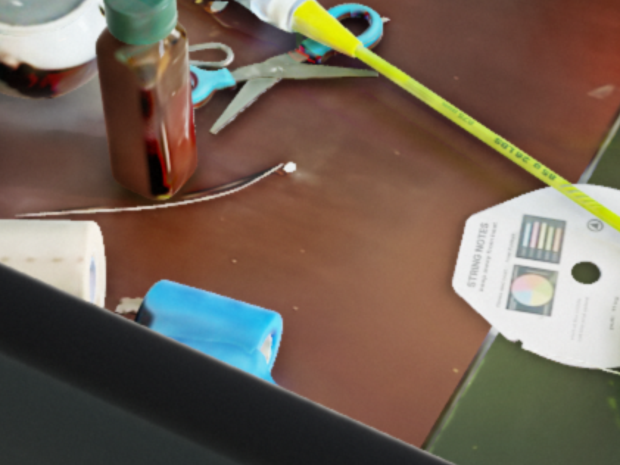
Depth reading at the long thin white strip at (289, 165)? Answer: roughly 102.5 centimetres
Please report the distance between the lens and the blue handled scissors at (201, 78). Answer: roughly 106.1 centimetres
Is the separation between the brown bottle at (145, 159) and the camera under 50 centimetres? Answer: no
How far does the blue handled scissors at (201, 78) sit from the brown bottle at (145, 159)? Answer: roughly 8.9 centimetres
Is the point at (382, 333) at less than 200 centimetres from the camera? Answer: yes
